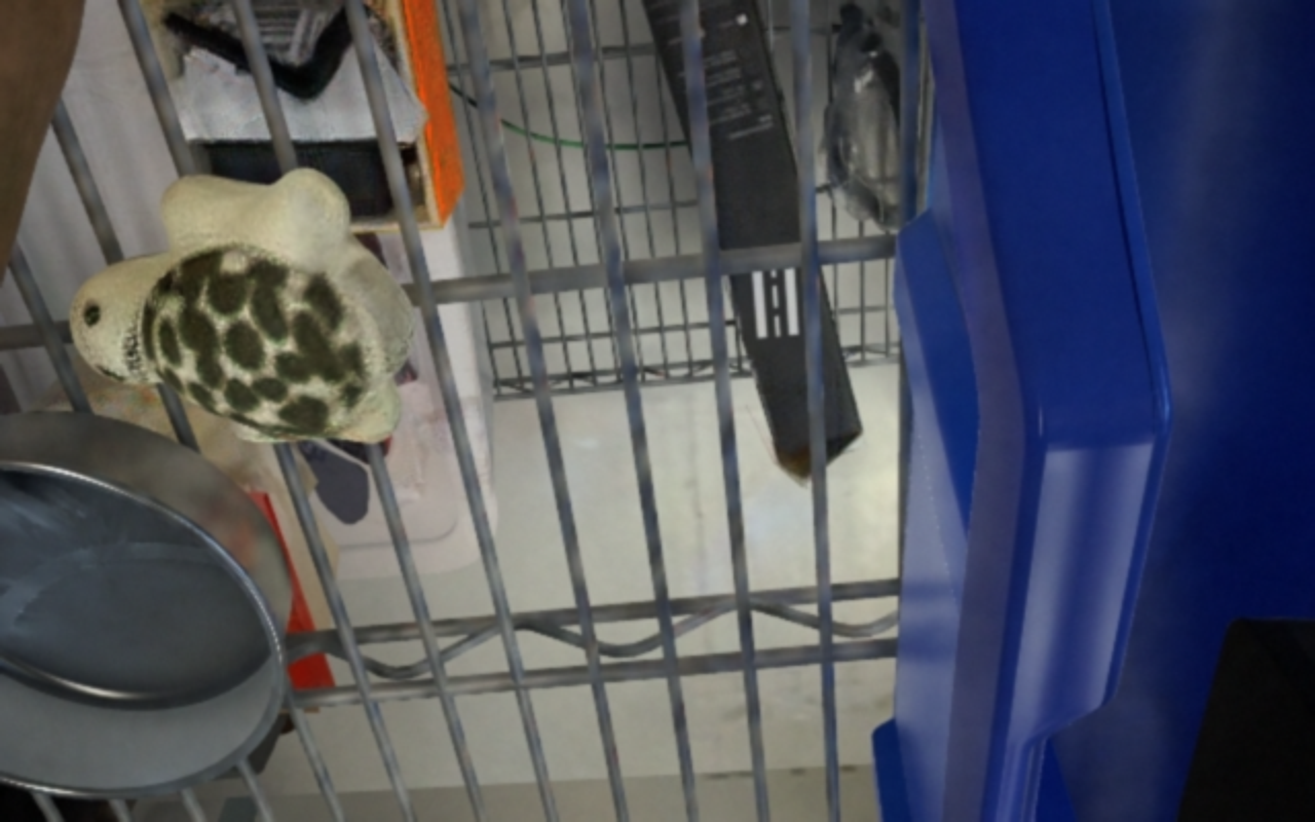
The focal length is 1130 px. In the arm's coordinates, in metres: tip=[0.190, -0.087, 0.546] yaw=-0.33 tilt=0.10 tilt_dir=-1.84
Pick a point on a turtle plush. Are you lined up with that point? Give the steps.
Turtle plush: at (296, 311)
Going straight down, the gripper lands: above the image
Gap right in the image: about -0.057 m
Gap up in the image: about -0.032 m
Image right, in the arm's axes = (cos(yaw), sin(yaw)) = (cos(-0.33), sin(-0.33)) = (0.946, -0.324)
Image up, in the arm's axes = (-sin(yaw), cos(yaw)) = (0.324, 0.946)
Move = gap right * image right + gap up * image up = -0.057 * (0.946, -0.324) + (-0.032) * (0.324, 0.946) = (-0.064, -0.012) m
Goal = tip + move = (0.190, -0.087) + (-0.064, -0.012) = (0.126, -0.099) m
Distance to move = sqrt((-0.064)^2 + (-0.012)^2) = 0.065 m
Lined up (within 0.02 m)? 0.065 >= 0.02, so no
